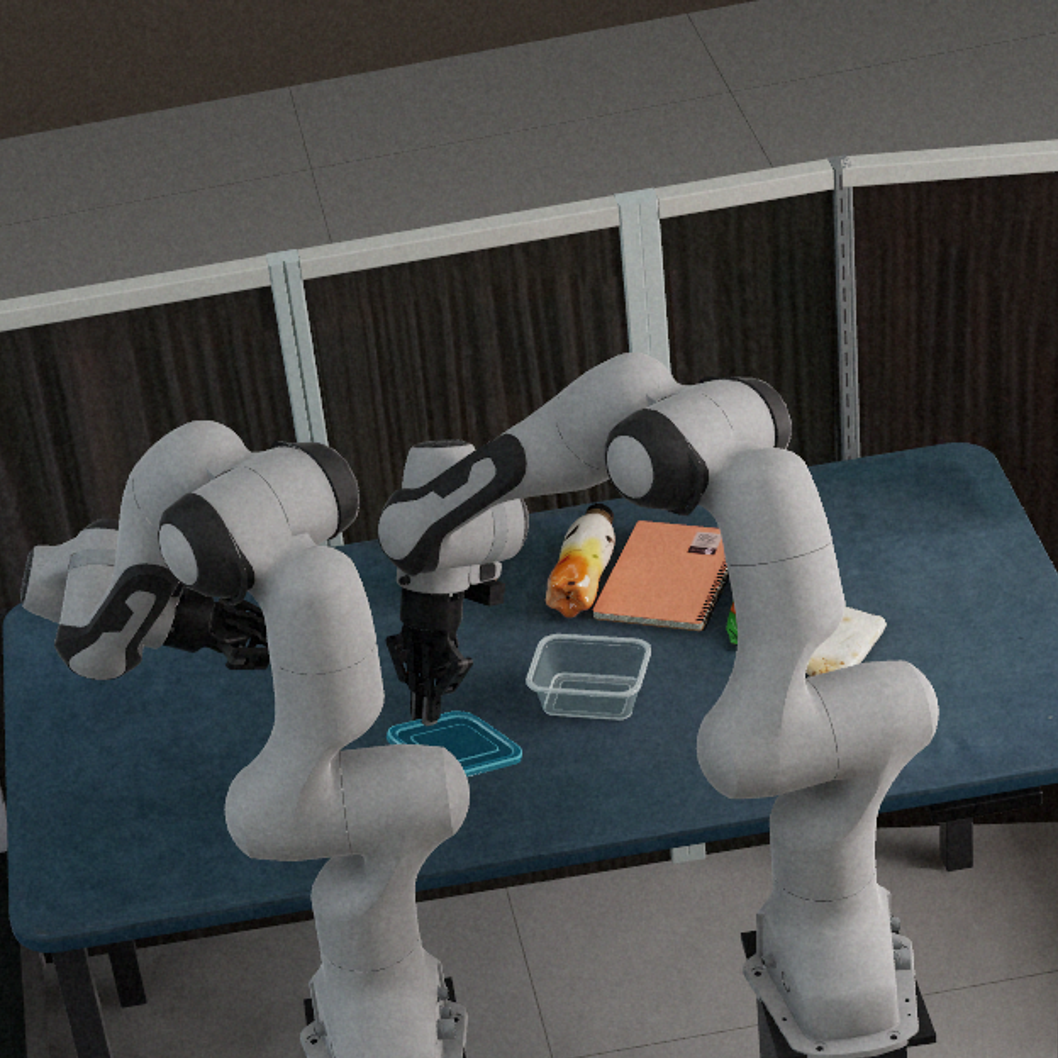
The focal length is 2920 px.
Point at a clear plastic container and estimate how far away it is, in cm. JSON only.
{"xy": [599, 672], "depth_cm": 371.6}
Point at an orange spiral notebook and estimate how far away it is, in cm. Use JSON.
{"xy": [651, 570], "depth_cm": 386.6}
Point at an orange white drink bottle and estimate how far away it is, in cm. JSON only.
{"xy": [585, 550], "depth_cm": 384.5}
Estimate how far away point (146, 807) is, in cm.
364.9
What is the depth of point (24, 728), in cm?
382.0
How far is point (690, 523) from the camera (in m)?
3.964
